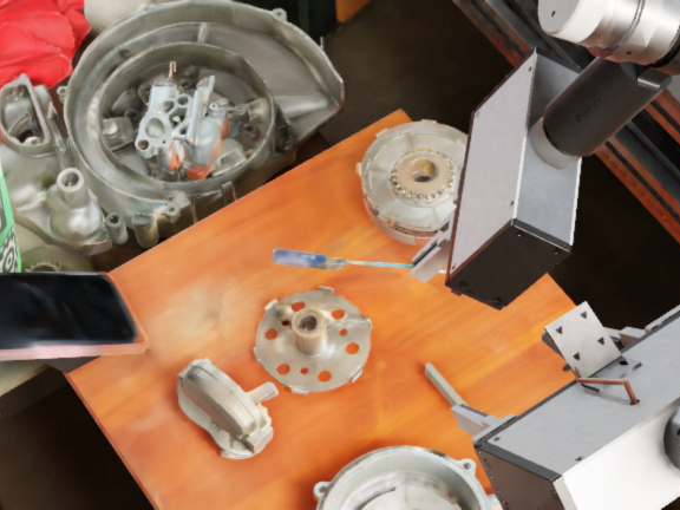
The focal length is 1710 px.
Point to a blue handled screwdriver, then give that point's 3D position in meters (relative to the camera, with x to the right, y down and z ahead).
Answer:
[287, 260], at (-0.038, 0.004, 1.233)

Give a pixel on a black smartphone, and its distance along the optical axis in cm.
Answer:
(7, 308), 123.2 cm

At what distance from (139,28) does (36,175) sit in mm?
178

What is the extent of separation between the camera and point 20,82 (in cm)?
146.4

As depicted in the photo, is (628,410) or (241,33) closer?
(628,410)

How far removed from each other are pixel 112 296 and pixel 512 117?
1.190 ft

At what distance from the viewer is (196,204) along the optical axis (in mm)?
1426

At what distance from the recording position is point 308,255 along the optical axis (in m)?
1.233

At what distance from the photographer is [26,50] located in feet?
4.833

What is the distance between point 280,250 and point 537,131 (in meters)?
0.238

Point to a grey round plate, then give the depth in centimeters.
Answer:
[311, 347], 127.6 centimeters

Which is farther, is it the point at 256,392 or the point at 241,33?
the point at 241,33

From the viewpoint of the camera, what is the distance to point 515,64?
4.417ft

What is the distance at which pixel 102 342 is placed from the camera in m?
1.262

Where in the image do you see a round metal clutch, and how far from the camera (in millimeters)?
(437, 213), 1314 millimeters

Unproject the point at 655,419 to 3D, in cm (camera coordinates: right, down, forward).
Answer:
(15.0, 7.8, 81.1)

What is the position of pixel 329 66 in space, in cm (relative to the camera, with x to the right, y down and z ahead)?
(-0.9, -16.3, 147.9)

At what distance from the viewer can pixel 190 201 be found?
1399mm

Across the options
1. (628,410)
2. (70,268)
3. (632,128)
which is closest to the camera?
(628,410)

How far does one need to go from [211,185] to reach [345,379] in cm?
23.3

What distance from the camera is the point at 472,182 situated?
1141 mm
